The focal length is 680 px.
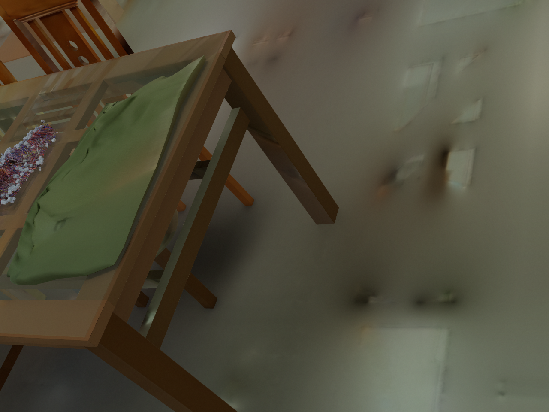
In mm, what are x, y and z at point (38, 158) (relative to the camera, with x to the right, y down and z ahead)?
(-631, -128, 1814)

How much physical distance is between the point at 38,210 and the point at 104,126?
0.899ft

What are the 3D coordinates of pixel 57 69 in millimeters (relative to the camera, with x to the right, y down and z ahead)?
(-697, -439, 2182)

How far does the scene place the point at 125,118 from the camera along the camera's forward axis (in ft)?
5.460

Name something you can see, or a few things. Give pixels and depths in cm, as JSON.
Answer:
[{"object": "green cloth", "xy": [83, 202], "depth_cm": 152.4}, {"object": "chair", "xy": [56, 20], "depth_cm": 200.0}]

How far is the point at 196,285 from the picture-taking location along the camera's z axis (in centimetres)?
220.1

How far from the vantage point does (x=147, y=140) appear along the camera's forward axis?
1582 millimetres

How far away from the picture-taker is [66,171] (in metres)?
1.622

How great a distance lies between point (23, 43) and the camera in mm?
2111

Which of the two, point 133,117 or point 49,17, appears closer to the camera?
point 133,117

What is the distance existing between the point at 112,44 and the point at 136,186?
669 millimetres

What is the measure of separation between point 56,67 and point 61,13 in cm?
24.6

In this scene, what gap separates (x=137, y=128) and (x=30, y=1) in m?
0.659

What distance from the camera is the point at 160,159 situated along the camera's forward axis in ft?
5.074

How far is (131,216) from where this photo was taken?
4.774 ft

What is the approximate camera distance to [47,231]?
4.964 ft

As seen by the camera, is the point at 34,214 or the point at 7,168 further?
the point at 7,168

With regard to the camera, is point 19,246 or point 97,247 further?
point 19,246
